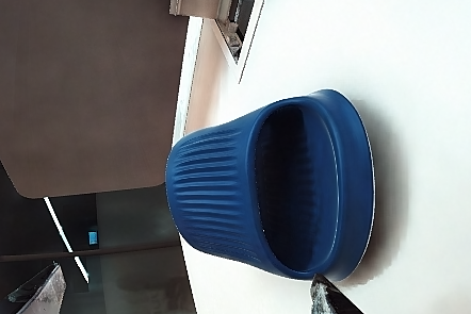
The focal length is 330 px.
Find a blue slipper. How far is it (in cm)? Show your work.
Location: (245, 168)
Edges: (253, 110), (295, 279)
Apparent size = √((295 - 253)² + (279 - 110)²) = 174 px
Real size ≈ 9.6 cm
Depth = focal length · real size / apparent size = 330 · 9.6 / 174 = 18.2 cm
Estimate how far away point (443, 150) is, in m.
0.11
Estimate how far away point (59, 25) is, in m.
0.34
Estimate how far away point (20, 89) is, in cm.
39.9
